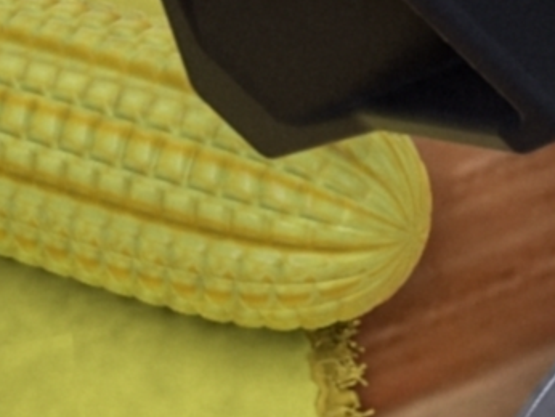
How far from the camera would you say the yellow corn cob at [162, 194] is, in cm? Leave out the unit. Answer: 49.5
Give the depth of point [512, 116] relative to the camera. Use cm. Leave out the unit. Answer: 37.5
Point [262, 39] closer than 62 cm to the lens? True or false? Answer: true
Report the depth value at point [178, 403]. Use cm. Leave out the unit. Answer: 50.7
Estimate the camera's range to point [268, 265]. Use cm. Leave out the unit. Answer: 49.3
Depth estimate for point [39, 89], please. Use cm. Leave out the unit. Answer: 50.5
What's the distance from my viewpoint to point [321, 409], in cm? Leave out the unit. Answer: 50.8
